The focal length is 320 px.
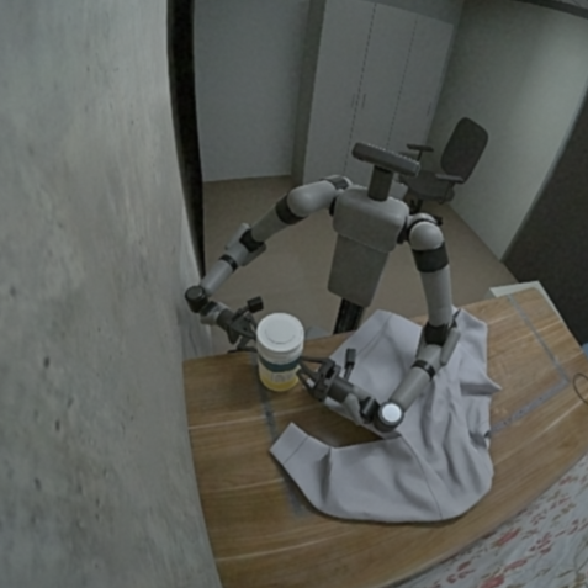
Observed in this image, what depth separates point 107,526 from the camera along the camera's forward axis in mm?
236

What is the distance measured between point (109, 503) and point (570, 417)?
1.262m

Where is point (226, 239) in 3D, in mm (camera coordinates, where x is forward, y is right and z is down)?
(2586, -558, -436)

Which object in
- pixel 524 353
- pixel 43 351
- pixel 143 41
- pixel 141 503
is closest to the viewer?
pixel 43 351

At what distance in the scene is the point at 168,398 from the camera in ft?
2.127

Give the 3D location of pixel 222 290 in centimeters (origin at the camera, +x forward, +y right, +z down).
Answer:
(222.9, -49.9, -2.3)

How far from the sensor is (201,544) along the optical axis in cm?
51.8

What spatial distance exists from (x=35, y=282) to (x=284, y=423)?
694 millimetres

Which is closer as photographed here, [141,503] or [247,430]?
[141,503]

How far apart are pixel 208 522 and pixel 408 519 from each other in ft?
1.520

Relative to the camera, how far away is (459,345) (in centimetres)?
89.3

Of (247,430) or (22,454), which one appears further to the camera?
(247,430)

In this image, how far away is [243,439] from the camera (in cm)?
76.1

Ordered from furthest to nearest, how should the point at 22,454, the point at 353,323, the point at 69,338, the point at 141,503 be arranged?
the point at 353,323
the point at 141,503
the point at 69,338
the point at 22,454

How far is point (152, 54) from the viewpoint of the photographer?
68.1 cm

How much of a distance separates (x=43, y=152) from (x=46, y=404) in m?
0.236

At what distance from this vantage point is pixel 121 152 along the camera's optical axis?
0.501 m

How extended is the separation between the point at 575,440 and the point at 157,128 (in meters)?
1.674

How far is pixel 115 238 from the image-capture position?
46.8 cm

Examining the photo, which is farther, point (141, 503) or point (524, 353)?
point (524, 353)

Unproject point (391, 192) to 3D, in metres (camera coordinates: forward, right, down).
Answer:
(0.919, 0.293, -0.307)

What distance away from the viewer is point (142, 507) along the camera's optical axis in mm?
338

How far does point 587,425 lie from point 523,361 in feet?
1.212
